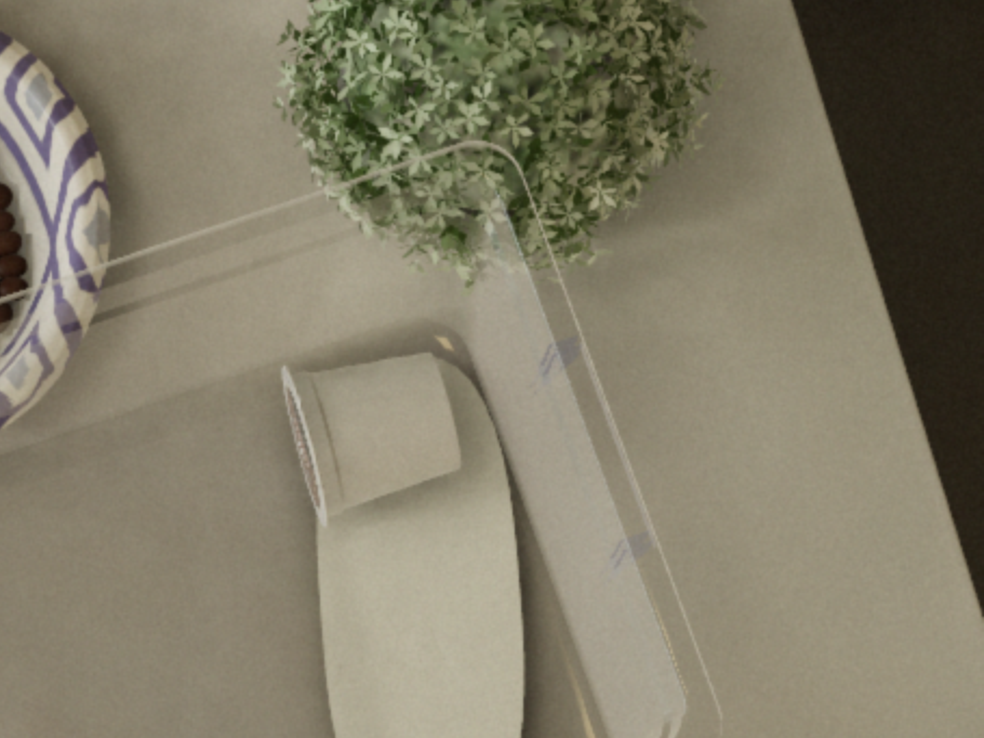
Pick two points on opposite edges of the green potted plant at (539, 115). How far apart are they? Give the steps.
Physical span: about 12.6 cm
Edges: (291, 115), (706, 115)
Apparent span = 706 - 291 = 415 px
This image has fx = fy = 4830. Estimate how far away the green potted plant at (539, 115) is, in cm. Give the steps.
Depth = focal length * physical span / apparent span = 4830 * 12.6 / 415 = 146.6 cm
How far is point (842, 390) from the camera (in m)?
1.509
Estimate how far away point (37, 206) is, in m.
1.516
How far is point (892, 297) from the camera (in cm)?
181.4
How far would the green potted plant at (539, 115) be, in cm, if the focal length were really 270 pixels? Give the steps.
Depth = focal length * physical span / apparent span = 270 * 12.6 / 415 = 8.2 cm
